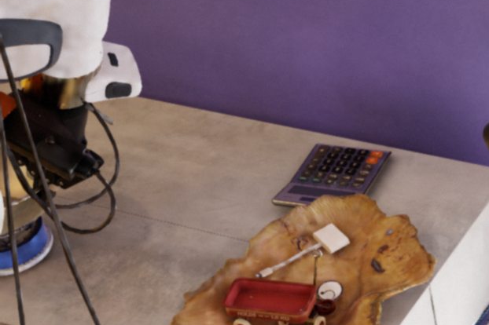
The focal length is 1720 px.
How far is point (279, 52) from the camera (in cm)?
220.4
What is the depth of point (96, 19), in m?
1.791
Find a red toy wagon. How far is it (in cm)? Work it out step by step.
Position in the image: (290, 300)
Endpoints: (224, 296), (317, 292)
Span in the image = √((317 − 224)² + (296 − 292)²) = 93 px
Real span ≈ 10.4 cm
Depth = focal length × real span ÷ span in the image = 1720 × 10.4 ÷ 93 = 192.3 cm
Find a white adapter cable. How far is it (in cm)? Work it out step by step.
Position in the image: (325, 235)
Endpoints: (261, 277), (341, 232)
Span in the image = √((341 − 261)² + (277 − 232)²) = 92 px
Real span ≈ 11.0 cm
Depth = focal length × real span ÷ span in the image = 1720 × 11.0 ÷ 92 = 205.7 cm
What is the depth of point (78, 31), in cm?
178.7
